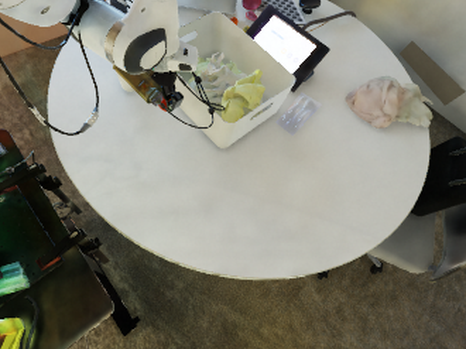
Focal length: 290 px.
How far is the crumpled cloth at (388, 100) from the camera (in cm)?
110.0
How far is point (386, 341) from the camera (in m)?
1.405
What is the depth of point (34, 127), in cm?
166.0
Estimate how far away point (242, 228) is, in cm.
81.5
